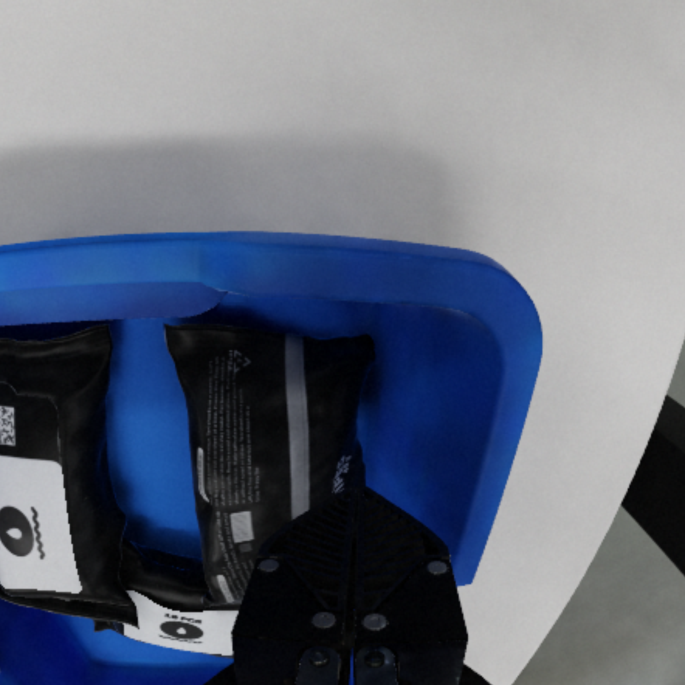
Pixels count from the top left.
Can you tell me which is farther away, the point at (76,101) or the point at (259,577)?
A) the point at (259,577) B) the point at (76,101)
=> B
What's the straight distance from the point at (11,684) over to the black packet at pixel (24,422)?
A) 389 millimetres B) 251 millimetres C) 162 millimetres
=> C
Can you see whether the point at (11,684) or the point at (493,392) is farther from the camera?
A) the point at (11,684) B) the point at (493,392)
=> A
So how far away from us is the black packet at pixel (24,422) in this picture?
A) 136 millimetres B) 255 millimetres
=> A
As seen in the photo, which lies farther from the camera: the point at (417,349) or the point at (679,182)?
A) the point at (417,349) B) the point at (679,182)
=> B
